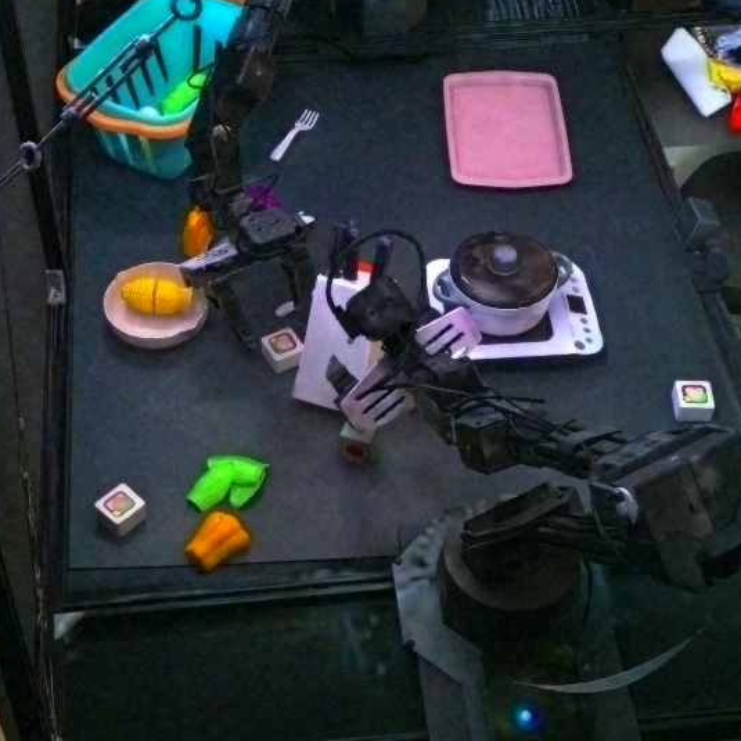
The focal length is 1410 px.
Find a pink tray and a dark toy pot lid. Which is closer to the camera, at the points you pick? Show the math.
Pink tray: pixel (489, 111), depth ≈ 184.0 cm
Dark toy pot lid: pixel (486, 262), depth ≈ 151.6 cm
Depths: 151.6 < 184.0
Answer: dark toy pot lid
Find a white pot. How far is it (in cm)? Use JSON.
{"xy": [525, 317], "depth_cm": 150.4}
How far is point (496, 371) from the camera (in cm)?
154.6
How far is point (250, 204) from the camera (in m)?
1.475
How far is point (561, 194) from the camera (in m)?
1.736
